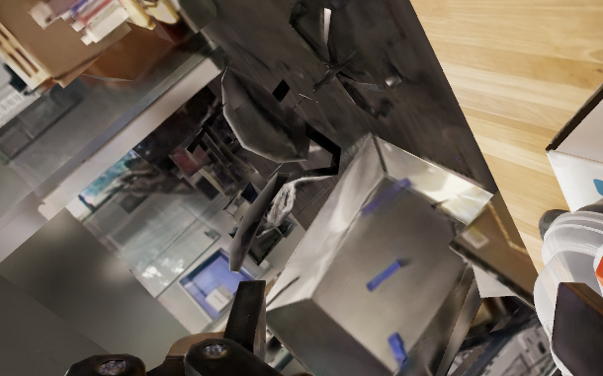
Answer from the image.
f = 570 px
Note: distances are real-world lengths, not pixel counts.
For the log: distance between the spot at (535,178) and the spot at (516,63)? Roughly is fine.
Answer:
about 15cm
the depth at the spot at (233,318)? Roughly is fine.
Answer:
about 13cm
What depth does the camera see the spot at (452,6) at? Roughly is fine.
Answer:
about 46cm
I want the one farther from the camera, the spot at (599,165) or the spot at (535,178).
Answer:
the spot at (535,178)
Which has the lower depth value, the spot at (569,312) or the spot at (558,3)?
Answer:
the spot at (569,312)
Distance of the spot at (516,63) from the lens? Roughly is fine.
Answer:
about 45cm
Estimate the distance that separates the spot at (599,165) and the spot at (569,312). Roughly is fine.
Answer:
about 14cm
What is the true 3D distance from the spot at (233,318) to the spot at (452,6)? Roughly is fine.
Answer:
about 40cm
